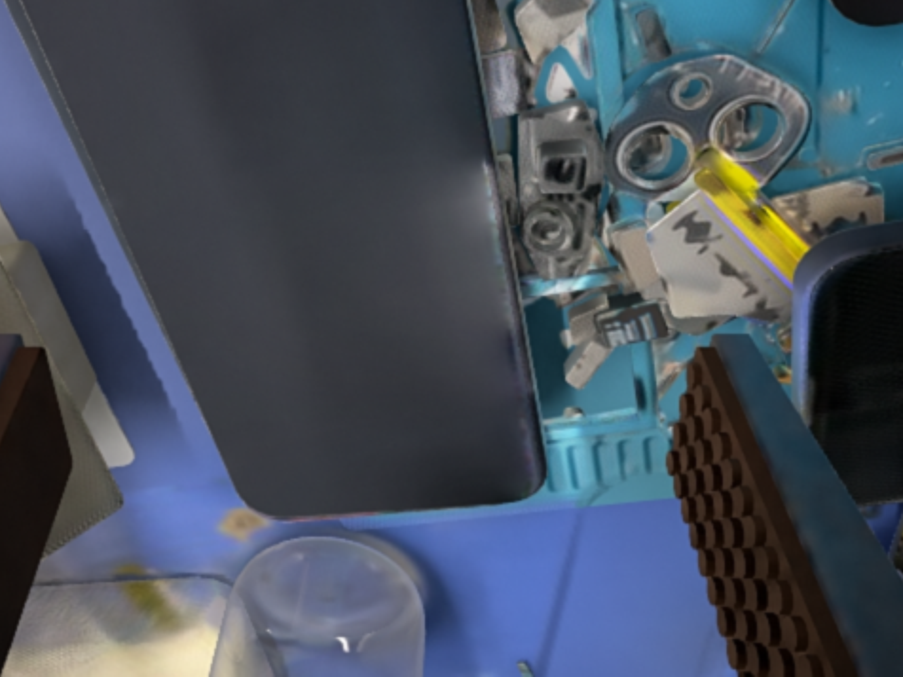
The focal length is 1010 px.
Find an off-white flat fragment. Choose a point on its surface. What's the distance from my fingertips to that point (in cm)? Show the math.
Where the fingertips would meet: pixel (368, 339), depth ≈ 13.7 cm
Off-white flat fragment: pixel (757, 283), depth ≈ 20.9 cm
Ahead = object depth - fingertip depth = 20.9 - 13.7 = 7.2 cm
Right of the fingertips ≈ 8.0 cm
Down from the fingertips ≈ -0.9 cm
Total distance = √(ahead² + right² + down²) = √(7.2² + 8.0² + (-0.9)²) = 10.8 cm
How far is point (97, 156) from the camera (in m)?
0.184
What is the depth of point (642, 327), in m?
0.220
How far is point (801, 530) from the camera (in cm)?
9.6
